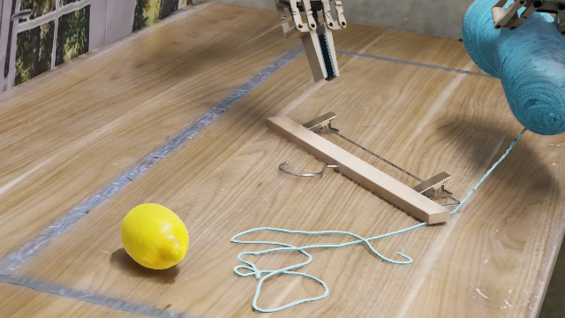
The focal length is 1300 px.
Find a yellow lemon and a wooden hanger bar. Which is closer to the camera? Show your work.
Yellow lemon: pixel (161, 238), depth ≈ 117.3 cm
Wooden hanger bar: pixel (324, 148), depth ≈ 155.9 cm
Compare the depths: 117.3 < 155.9
Closer to the camera: yellow lemon
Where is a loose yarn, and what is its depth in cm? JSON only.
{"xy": [273, 273], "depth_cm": 121.2}
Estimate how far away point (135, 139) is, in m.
1.570
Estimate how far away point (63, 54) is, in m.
1.866
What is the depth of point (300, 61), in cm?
201.1
